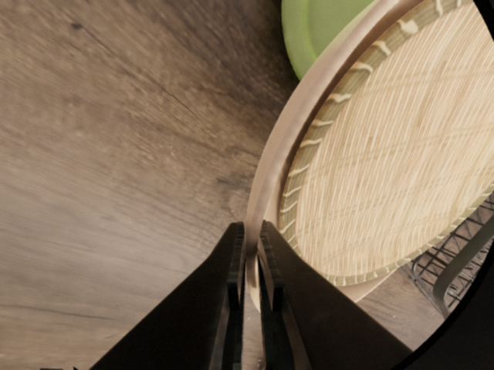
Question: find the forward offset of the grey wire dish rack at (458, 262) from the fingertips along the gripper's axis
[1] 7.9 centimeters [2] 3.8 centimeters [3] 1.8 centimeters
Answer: [1] 7.9 centimeters

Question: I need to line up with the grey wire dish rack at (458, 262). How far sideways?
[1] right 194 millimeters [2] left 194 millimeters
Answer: [1] right 194 millimeters

